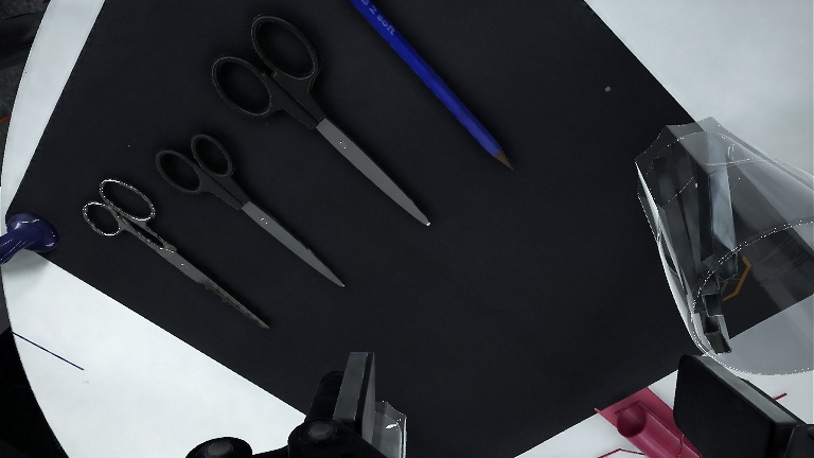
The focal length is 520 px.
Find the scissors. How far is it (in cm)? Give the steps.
Pixel: (283, 86)
Edges: (269, 70), (428, 225)
Apparent size = √((428 - 269)² + (225 - 70)²) = 222 px
Physical size ≈ 13.1 cm
Depth = focal length × physical size / apparent size = 520 × 13.1 / 222 = 30.7 cm
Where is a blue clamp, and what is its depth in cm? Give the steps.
Pixel: (32, 231)
Edges: (18, 214), (29, 251)
Apparent size = √((29 - 18)² + (251 - 214)²) = 39 px
Physical size ≈ 2.8 cm
Depth = focal length × physical size / apparent size = 520 × 2.8 / 39 = 37.3 cm
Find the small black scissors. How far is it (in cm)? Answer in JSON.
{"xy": [244, 201], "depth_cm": 33.3}
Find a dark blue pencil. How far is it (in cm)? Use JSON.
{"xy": [481, 135], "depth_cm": 29.1}
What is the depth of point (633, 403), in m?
0.405
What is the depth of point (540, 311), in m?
0.365
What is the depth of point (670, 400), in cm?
40.2
